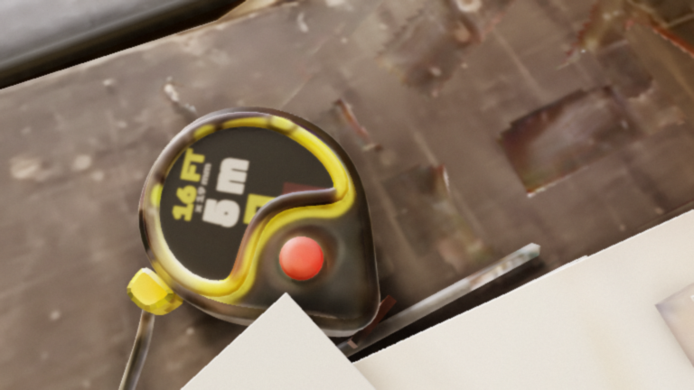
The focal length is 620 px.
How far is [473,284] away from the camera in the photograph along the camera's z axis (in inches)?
8.36

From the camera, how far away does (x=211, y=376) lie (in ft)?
0.492

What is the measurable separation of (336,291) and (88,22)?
0.480 ft

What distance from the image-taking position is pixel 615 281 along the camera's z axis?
0.185m

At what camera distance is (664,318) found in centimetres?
18.1

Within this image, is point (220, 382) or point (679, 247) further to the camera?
point (679, 247)

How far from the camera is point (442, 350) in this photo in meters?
0.174

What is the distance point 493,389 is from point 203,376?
0.080 metres

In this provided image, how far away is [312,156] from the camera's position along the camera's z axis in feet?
0.617

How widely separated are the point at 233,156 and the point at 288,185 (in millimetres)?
19

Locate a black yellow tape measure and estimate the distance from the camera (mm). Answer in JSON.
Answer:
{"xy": [220, 246], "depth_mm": 179}

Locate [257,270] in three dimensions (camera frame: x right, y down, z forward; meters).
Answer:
(-0.026, 0.022, 0.178)

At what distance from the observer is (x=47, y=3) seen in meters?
0.237

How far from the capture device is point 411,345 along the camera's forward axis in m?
0.174

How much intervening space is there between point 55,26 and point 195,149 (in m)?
0.095

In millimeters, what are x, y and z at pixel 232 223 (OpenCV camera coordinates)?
(-33, 8, 181)

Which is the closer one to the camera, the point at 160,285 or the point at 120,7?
the point at 160,285

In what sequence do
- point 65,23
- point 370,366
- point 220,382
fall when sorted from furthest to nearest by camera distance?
point 65,23 → point 370,366 → point 220,382
